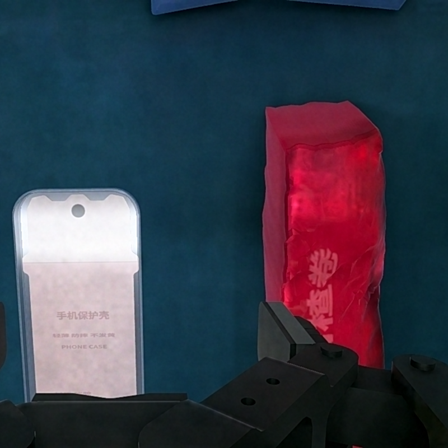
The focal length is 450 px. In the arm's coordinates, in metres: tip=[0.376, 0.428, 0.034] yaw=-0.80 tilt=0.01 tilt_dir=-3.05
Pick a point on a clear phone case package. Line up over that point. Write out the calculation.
Clear phone case package: pixel (97, 327)
Going straight down, the gripper lands at: (146, 257)
Gap right in the image ≈ -0.026 m
Gap up in the image ≈ -0.037 m
Image right, in the arm's axes = (cos(yaw), sin(yaw)) = (cos(-0.80), sin(-0.80)) = (0.697, -0.717)
Image up, in the arm's axes = (-sin(yaw), cos(yaw)) = (0.717, 0.697)
Move = gap right × image right + gap up × image up = -0.026 × (0.697, -0.717) + (-0.037) × (0.717, 0.697) = (-0.045, -0.007) m
Target = tip + move = (0.376, 0.428) + (-0.045, -0.007) = (0.331, 0.421) m
Distance to move = √((-0.045)² + (-0.007)²) = 0.046 m
Lined up to begin with (within 0.02 m)? 0.046 ≥ 0.02, so no
